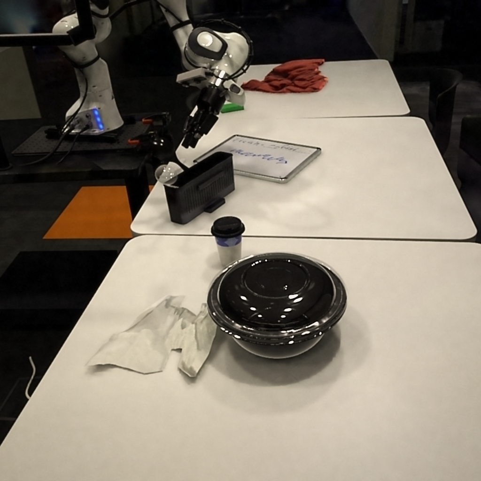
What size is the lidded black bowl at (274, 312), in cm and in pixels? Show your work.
True span ≈ 26.5 cm
Edge pixels: (205, 298), (348, 298)
Apparent span = 348 − 205 = 143 px
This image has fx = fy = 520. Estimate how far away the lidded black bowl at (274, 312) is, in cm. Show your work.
Depth = focal length × true span / apparent span = 520 × 26.5 / 143 = 96.4 cm
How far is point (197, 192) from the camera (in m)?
1.436
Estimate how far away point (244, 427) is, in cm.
85.7
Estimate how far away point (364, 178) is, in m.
1.610
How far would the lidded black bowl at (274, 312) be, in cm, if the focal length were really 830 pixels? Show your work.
Depth = focal length × true span / apparent span = 830 × 26.5 / 143 = 153.8 cm
